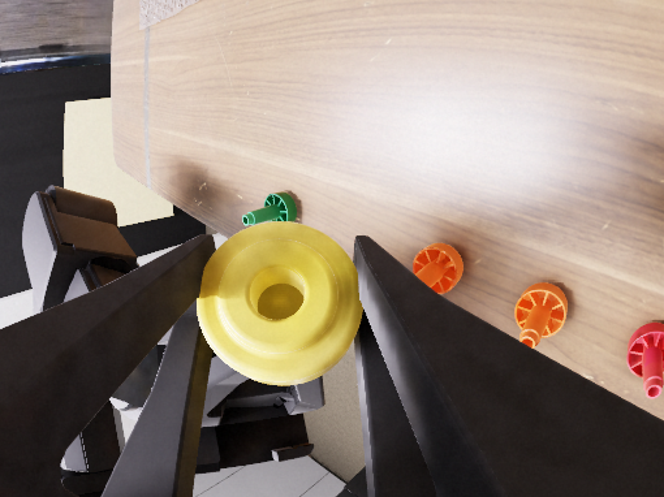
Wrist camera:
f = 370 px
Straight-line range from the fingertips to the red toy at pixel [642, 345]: 22.6 centimetres.
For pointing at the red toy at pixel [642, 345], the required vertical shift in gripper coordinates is down.
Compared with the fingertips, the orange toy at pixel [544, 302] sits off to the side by 14.3 centimetres right.
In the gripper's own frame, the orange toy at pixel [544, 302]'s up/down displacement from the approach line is 9.3 centimetres down.
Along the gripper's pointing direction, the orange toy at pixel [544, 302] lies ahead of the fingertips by 6.5 centimetres.
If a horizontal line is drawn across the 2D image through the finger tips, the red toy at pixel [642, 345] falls below it.
